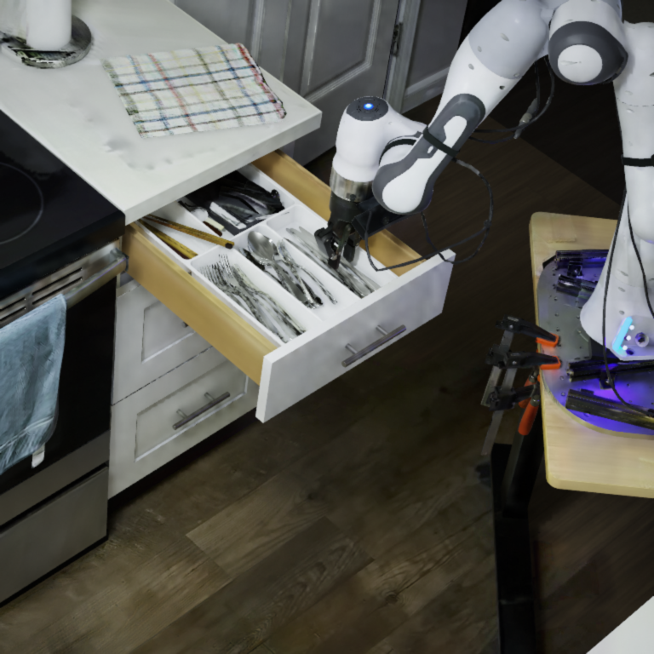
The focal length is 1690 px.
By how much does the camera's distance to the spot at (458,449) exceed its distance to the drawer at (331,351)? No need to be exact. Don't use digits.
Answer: Ninety-four centimetres.
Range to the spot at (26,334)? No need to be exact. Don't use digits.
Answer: Two hundred eighty-one centimetres.
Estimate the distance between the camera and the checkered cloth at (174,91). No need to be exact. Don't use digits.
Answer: Three hundred eighteen centimetres.
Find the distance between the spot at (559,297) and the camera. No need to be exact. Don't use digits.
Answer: Three hundred fourteen centimetres.
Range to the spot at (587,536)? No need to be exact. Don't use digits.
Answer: Three hundred seventy-two centimetres.
